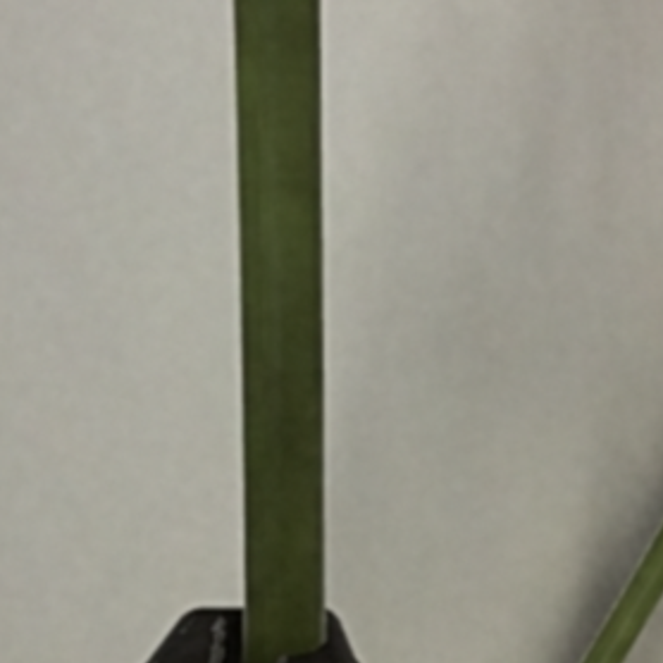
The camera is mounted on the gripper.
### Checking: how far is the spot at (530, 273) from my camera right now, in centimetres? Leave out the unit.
20

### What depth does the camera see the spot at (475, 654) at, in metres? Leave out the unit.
0.19

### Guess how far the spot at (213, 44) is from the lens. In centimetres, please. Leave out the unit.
22

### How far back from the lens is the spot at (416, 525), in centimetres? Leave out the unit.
20

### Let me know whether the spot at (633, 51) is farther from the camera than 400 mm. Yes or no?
no

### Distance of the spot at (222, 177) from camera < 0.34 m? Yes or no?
yes

